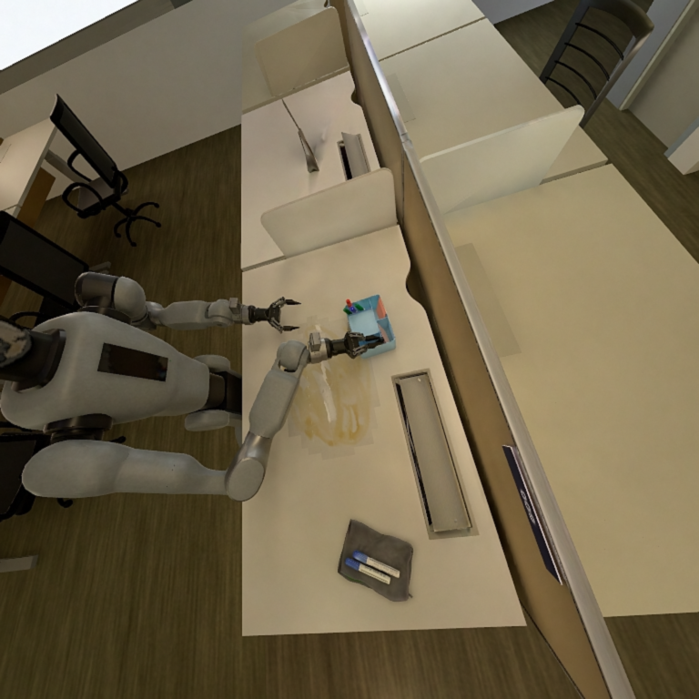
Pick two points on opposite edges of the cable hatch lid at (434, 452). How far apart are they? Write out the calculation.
Actual size ≈ 10.4 cm
Edges: (416, 457), (448, 449)
Size in pixels = √((448 − 416)² + (457 − 449)²) = 33 px
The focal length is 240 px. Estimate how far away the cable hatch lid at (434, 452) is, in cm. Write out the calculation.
Depth = focal length × actual size ÷ size in pixels = 240 × 10.4 ÷ 33 = 75.6 cm
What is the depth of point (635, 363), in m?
0.74
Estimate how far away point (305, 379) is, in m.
0.95
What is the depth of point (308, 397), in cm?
92.6
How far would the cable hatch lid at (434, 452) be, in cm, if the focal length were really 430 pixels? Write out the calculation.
Depth = focal length × actual size ÷ size in pixels = 430 × 10.4 ÷ 33 = 135.5 cm
